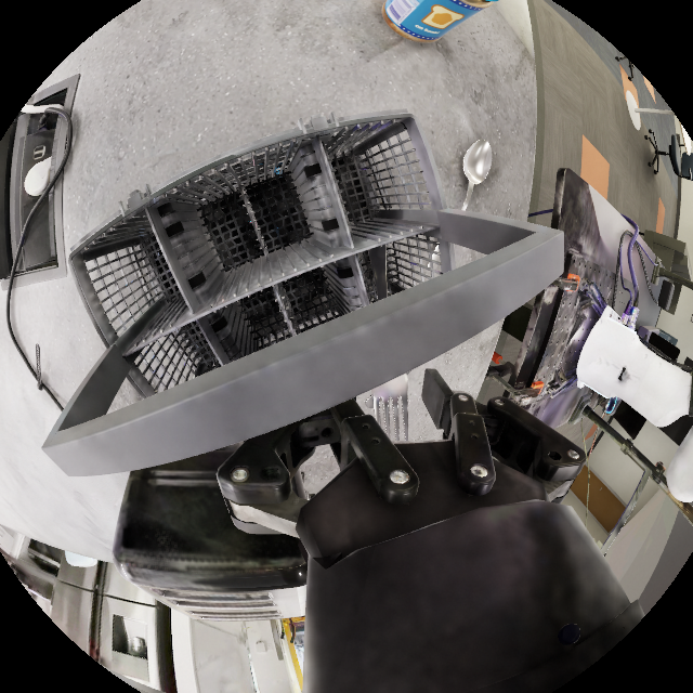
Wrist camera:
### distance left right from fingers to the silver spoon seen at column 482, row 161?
I'd say 13.2 centimetres to the right.

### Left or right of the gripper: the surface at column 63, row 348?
I'd say left.

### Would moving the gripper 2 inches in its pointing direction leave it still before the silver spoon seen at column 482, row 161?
yes

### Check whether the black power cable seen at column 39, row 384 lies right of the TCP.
no

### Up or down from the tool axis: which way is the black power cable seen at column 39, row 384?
It's down.

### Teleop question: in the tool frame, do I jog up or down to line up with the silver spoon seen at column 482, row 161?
Move up.

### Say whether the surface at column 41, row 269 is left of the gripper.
yes

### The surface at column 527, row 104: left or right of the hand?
Confirmed: right.

